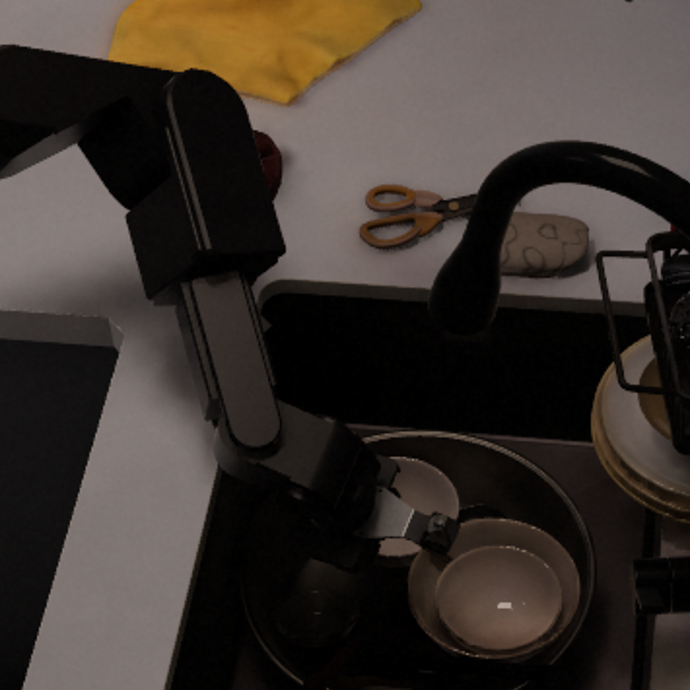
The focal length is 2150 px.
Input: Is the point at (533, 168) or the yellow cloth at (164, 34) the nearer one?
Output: the point at (533, 168)
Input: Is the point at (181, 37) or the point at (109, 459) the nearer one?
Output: the point at (109, 459)
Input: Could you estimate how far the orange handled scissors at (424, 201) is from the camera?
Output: 198 centimeters
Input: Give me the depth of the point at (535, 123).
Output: 206 centimeters
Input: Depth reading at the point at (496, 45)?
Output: 213 centimeters
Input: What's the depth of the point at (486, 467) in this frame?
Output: 196 centimeters
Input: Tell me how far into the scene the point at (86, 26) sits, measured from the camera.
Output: 219 centimeters
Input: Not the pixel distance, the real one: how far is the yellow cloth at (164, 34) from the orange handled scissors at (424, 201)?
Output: 36 centimeters
